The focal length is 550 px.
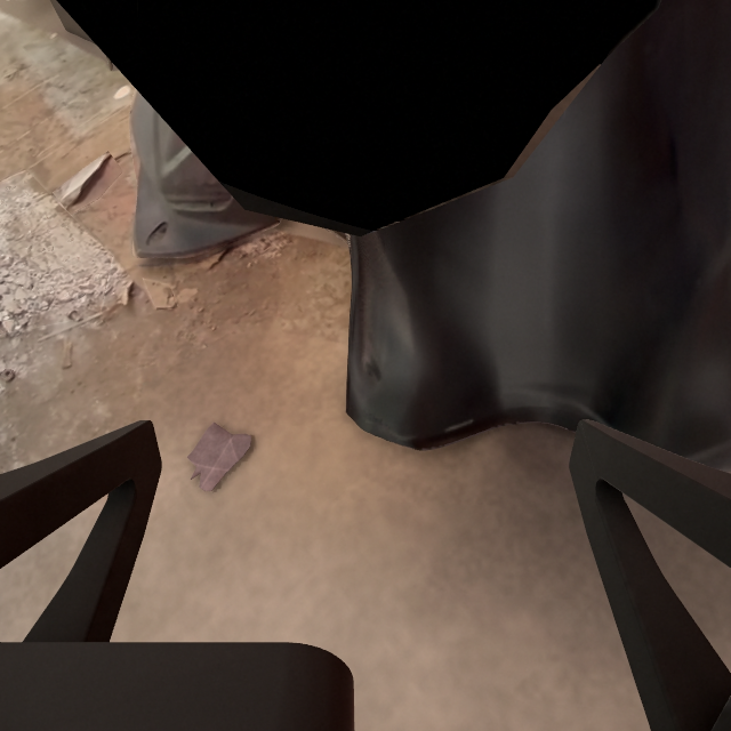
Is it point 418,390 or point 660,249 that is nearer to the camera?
point 660,249

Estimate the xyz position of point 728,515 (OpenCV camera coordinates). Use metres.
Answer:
(0.051, 0.021, 0.077)

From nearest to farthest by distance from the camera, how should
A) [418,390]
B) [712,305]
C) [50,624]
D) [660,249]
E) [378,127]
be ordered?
[378,127] → [50,624] → [712,305] → [660,249] → [418,390]

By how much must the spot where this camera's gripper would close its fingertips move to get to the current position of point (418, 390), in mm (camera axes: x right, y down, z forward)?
(53, 6, 414)

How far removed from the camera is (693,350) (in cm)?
42.4

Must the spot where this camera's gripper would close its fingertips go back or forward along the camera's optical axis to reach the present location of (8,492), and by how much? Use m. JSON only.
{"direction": "back", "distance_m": 0.050}

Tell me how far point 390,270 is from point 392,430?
0.160 metres

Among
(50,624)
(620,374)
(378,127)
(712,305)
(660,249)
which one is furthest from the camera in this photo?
(620,374)

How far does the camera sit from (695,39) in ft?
1.277

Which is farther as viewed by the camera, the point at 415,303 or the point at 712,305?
the point at 415,303

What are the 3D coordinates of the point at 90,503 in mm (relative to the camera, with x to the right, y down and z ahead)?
(-50, 25, 100)

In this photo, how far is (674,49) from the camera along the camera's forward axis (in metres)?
0.418

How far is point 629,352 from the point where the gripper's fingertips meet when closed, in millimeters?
421

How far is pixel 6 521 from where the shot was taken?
0.078 metres

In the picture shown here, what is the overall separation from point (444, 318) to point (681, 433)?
0.238m

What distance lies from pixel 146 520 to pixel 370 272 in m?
0.449

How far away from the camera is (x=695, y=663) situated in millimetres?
97

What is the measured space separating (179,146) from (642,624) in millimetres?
665

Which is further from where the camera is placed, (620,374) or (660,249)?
(620,374)

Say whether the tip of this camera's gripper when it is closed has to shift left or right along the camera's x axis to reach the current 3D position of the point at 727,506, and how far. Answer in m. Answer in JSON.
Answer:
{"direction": "right", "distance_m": 0.051}

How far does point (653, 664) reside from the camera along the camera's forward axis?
3.83 inches

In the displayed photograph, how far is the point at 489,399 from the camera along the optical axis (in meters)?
0.555

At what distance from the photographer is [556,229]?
53.1 cm

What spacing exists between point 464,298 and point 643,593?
0.472 m

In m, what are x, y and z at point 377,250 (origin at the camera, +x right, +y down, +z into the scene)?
(0.012, -0.115, 0.545)

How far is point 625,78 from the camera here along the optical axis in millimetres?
484

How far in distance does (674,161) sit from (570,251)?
116mm
